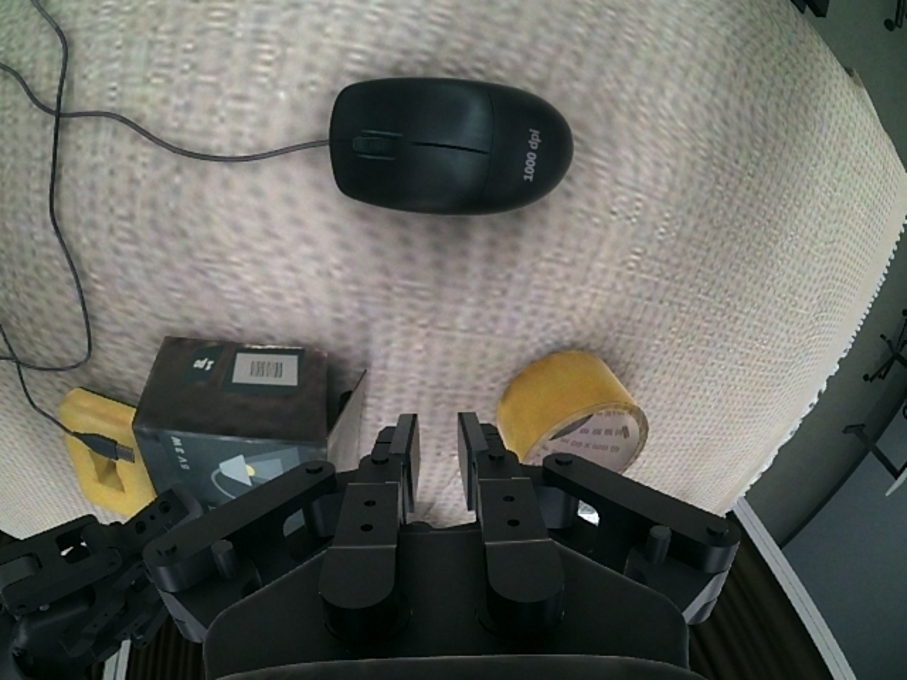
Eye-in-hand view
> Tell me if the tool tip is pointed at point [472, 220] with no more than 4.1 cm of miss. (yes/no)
no
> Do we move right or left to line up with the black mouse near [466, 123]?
Should be right.
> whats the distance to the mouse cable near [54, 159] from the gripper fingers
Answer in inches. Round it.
Distance is 10 in.
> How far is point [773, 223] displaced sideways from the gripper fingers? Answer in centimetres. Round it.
Estimate: 25 cm right.
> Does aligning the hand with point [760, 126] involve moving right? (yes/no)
yes
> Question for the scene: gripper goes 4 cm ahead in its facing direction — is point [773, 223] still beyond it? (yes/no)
yes
